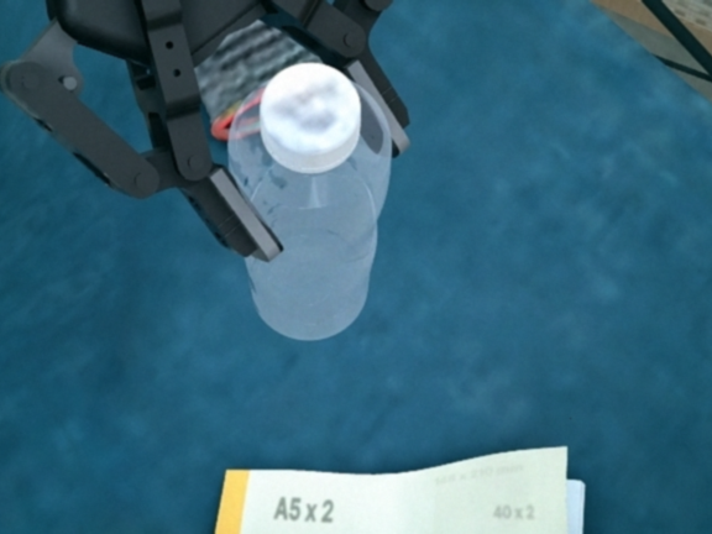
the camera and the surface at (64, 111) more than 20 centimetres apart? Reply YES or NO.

YES

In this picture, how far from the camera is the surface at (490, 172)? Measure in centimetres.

66.8

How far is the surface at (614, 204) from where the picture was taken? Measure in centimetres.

66.1

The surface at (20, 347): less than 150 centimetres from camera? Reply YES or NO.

YES

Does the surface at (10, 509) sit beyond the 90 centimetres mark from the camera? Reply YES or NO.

NO

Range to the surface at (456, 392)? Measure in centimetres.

62.6

